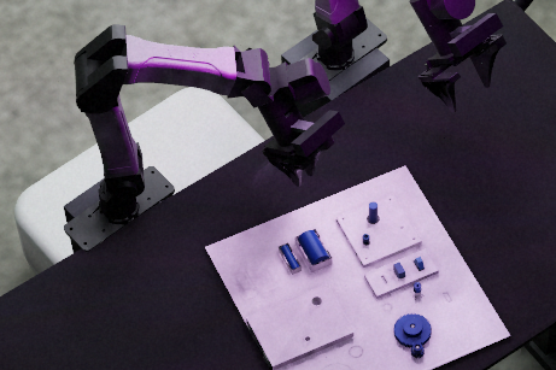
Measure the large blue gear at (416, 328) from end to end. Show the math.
True span ≈ 6.3 cm
Edges: (394, 333), (431, 326)
Apparent span = √((431 - 394)² + (333 - 326)²) = 38 px
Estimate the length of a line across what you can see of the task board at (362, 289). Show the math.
True span ≈ 38.8 cm
Edges: (252, 337), (457, 249)
Apparent span = √((457 - 252)² + (337 - 249)²) = 223 px
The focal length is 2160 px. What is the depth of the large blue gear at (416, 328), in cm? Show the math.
Depth = focal length × true span / apparent span = 2160 × 6.3 / 38 = 358.1 cm
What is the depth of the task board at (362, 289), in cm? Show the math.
Depth = focal length × true span / apparent span = 2160 × 38.8 / 223 = 375.8 cm
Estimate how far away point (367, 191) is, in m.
3.754
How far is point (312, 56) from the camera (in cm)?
393.2
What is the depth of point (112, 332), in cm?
362.6
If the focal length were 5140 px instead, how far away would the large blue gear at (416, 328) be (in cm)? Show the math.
Depth = focal length × true span / apparent span = 5140 × 6.3 / 38 = 852.2 cm
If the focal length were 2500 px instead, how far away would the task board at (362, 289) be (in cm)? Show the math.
Depth = focal length × true span / apparent span = 2500 × 38.8 / 223 = 435.0 cm
